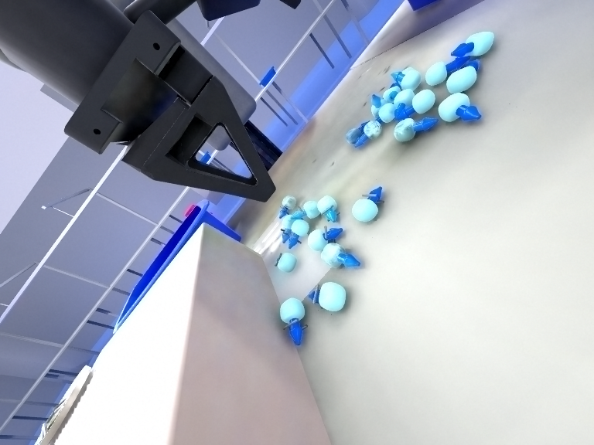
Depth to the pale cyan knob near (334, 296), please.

roughly 9.5 centimeters

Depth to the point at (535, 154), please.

roughly 7.7 centimeters

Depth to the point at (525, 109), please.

roughly 8.9 centimeters

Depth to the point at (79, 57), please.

roughly 9.8 centimeters

